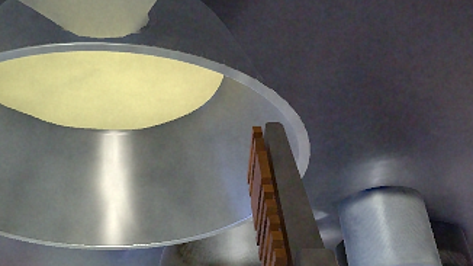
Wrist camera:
Q: Planning a pinch grasp on the silver container at pixel <402, 214>: how wide is it? Tell me briefly.
A: The span of the silver container at pixel <402, 214> from edge to edge is 5.8cm.
